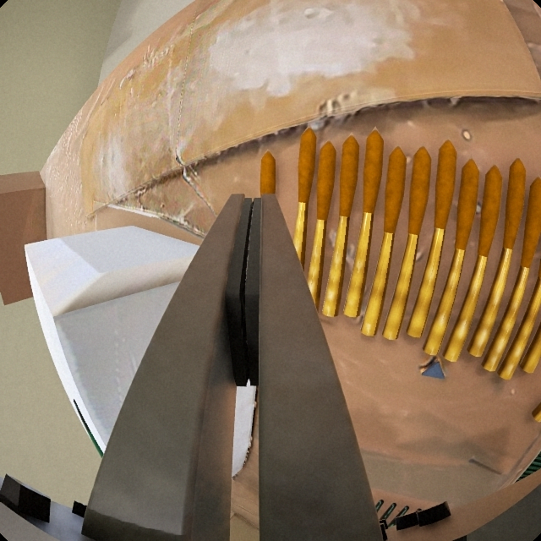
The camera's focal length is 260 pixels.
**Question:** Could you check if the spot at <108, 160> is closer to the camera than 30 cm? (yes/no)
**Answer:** Yes.

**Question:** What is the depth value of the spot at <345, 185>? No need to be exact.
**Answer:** 8 cm.

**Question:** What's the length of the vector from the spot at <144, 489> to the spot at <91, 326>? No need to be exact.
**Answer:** 7 cm.

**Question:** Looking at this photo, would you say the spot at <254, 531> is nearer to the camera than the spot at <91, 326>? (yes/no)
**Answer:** No.

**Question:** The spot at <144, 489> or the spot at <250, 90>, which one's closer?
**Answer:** The spot at <144, 489>.

